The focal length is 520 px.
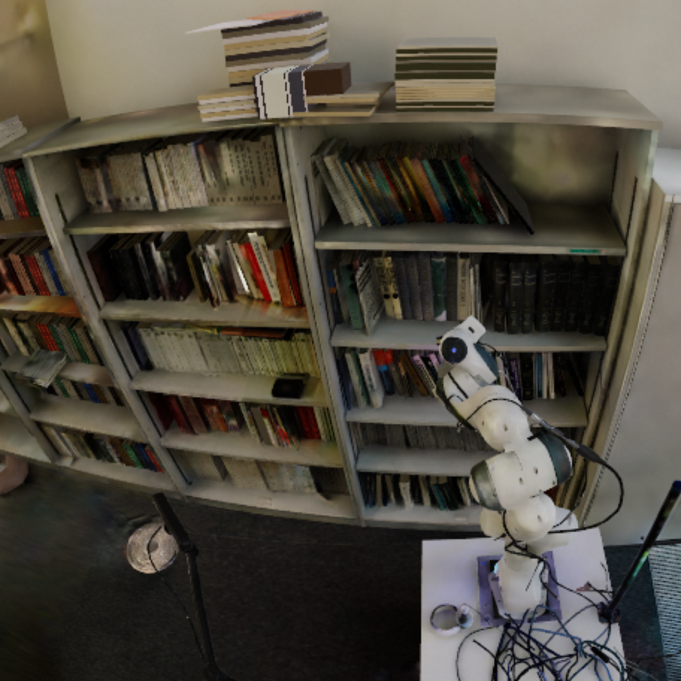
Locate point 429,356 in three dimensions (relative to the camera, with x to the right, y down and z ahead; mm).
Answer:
(331, 60, 1943)

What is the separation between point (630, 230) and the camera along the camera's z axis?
132.8cm

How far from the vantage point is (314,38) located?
1286mm

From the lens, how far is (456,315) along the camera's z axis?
5.923 ft

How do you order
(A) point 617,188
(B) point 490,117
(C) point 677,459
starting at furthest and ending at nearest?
(C) point 677,459
(A) point 617,188
(B) point 490,117

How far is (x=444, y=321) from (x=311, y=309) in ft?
1.56

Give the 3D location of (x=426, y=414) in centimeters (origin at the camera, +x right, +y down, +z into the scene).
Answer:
(33.1, 29.1, 201.8)

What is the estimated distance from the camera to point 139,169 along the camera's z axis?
167.8cm

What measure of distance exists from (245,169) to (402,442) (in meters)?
1.35

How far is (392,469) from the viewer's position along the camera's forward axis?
223.9 cm

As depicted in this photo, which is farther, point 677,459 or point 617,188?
point 677,459

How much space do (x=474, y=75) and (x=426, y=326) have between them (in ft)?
3.01

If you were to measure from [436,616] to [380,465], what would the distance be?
89.0 centimetres

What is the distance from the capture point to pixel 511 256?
5.194ft

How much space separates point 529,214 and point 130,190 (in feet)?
4.55

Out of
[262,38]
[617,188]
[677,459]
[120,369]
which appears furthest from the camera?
[120,369]

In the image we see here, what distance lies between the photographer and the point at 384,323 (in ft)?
6.09

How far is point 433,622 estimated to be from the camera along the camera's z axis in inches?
55.91

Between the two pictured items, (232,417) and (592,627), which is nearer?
(592,627)

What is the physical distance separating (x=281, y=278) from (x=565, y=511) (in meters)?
1.18

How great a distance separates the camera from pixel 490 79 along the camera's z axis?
1.10 metres

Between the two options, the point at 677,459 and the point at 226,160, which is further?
the point at 677,459

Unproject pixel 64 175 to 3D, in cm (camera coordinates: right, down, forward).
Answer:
(-107.3, -59.0, 175.3)
